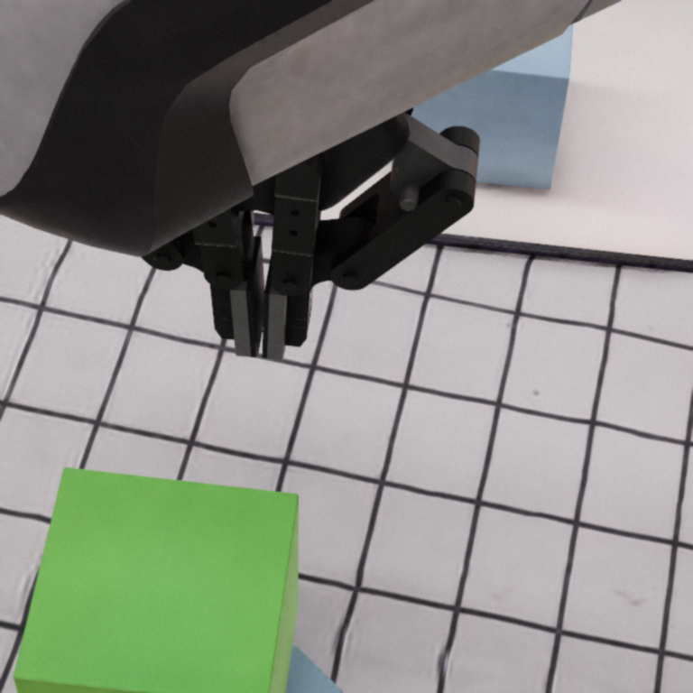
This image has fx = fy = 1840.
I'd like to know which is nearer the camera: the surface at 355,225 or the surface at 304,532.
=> The surface at 355,225.
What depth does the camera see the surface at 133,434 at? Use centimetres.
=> 73 cm.
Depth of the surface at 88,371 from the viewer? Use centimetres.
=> 74 cm.
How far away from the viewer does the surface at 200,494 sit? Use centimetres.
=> 55 cm.
